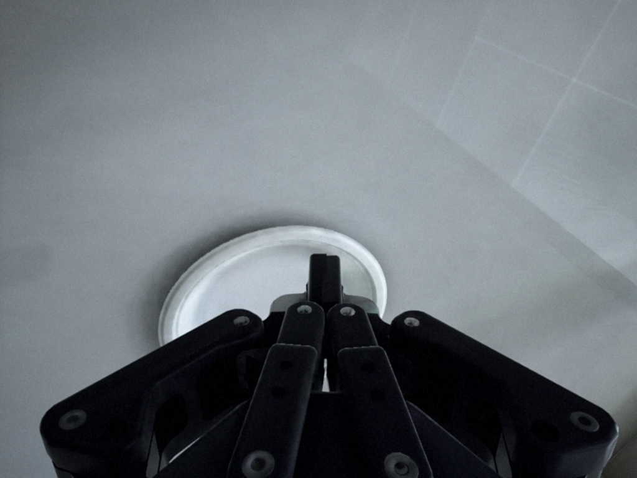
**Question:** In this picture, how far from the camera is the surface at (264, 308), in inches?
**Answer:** 12.3 in.

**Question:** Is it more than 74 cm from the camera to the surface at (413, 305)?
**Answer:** No.

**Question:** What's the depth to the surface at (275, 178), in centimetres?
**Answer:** 25.8 cm.

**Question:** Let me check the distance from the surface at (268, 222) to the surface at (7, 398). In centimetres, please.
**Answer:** 20.6 cm.

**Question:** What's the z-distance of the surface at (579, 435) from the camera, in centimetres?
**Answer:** 9.4 cm.

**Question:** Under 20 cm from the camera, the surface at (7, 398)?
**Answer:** No.

